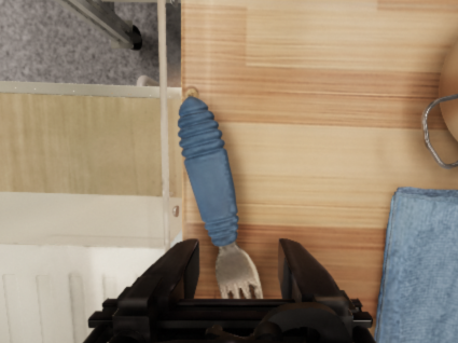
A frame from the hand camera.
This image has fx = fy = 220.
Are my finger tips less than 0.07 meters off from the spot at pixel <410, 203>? no
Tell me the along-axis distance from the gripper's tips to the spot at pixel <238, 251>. 0.005 meters
